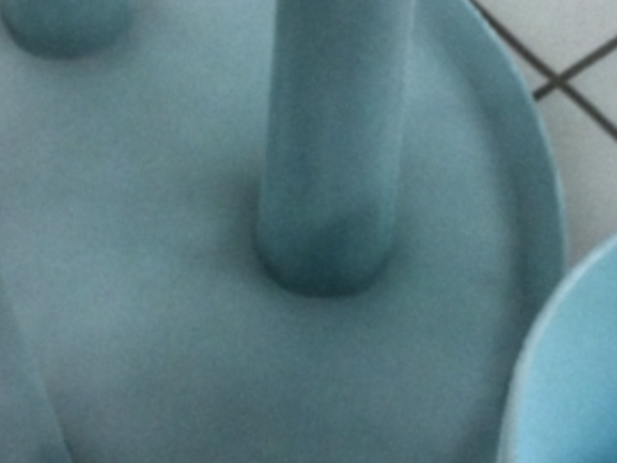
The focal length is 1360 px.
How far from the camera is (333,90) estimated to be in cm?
19.2

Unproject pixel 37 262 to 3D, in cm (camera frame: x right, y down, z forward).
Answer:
(-4.6, 0.5, 23.8)

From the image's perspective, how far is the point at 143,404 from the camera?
8.83 inches

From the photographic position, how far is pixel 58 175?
0.248 meters

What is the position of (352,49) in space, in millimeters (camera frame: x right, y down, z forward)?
(6, -25, 185)

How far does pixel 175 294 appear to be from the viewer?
0.773 ft

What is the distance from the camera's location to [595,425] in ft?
0.619

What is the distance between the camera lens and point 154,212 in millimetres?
244

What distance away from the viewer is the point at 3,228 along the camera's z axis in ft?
0.791

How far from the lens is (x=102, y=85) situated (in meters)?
0.259

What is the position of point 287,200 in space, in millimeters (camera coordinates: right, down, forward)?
(-3, -5, 218)

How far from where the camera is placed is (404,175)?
0.251m
